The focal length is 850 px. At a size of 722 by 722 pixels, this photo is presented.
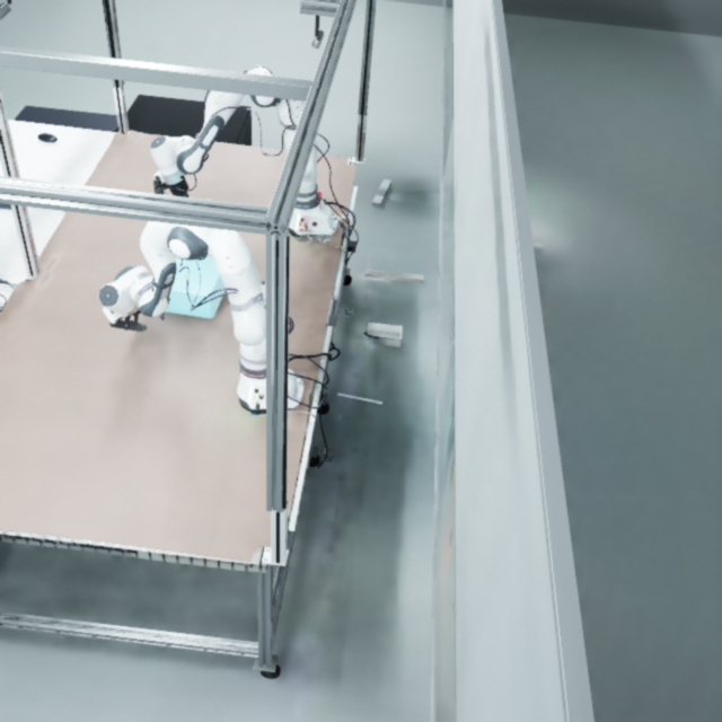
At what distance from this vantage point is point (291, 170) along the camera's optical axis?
1.782 meters

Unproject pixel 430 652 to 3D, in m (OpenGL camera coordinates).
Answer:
(0.251, -1.054, -3.057)

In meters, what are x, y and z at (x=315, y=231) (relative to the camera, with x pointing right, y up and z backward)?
(-0.194, 0.550, -3.602)

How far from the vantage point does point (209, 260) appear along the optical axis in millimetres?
3299

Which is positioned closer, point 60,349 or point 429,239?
point 60,349

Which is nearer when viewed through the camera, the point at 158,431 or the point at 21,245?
the point at 158,431

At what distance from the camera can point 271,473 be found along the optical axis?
2132mm

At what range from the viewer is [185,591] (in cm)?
316.6

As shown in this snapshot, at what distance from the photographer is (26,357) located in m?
2.966

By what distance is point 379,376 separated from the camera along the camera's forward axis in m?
4.126

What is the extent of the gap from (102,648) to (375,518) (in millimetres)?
1153

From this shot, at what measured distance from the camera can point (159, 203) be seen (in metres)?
1.629

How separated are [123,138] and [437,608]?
105.72 inches

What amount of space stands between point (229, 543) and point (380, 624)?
926 mm

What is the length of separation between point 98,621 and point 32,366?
0.948 metres

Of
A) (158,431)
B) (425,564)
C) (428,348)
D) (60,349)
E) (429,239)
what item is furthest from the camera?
(429,239)

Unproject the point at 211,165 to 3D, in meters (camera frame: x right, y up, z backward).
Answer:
(-0.714, 0.934, -4.039)

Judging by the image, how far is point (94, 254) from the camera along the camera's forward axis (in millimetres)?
3442

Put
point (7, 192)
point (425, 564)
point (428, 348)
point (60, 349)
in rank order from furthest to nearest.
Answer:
point (428, 348), point (425, 564), point (60, 349), point (7, 192)

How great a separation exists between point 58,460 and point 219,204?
1.342 metres

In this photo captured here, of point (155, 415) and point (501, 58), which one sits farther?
point (501, 58)

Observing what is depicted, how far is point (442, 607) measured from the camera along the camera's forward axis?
2913 mm

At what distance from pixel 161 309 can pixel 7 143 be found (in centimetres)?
82.5
